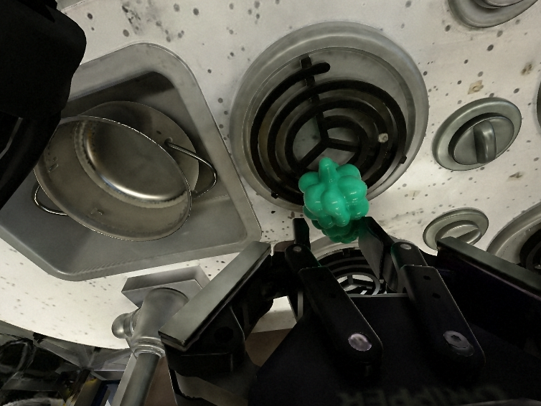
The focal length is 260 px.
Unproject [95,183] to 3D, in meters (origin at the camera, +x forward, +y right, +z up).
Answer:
(0.279, -0.186, 0.020)

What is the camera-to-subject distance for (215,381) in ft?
0.24

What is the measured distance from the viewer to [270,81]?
159 mm

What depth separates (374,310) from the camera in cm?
8.7

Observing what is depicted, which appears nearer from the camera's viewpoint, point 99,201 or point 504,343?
point 504,343

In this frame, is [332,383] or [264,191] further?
[264,191]

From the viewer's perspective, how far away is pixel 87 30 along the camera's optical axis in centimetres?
15.1

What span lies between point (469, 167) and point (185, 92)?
0.689 ft

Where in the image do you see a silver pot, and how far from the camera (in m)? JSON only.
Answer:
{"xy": [151, 171], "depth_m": 0.286}

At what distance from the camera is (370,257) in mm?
147

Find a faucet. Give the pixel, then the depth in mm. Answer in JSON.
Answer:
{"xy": [138, 390], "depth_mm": 218}

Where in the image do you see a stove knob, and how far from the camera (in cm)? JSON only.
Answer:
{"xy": [473, 145], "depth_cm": 17.6}

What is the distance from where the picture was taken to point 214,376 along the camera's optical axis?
0.07 meters

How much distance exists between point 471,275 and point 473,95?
0.13 metres

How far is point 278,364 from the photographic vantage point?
0.07 meters

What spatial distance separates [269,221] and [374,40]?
15.5 centimetres

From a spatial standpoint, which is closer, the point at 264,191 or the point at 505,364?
the point at 505,364

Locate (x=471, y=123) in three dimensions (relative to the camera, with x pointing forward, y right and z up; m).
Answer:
(0.169, 0.130, 0.052)

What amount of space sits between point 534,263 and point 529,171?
11.2cm

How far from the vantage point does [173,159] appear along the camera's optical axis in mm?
207
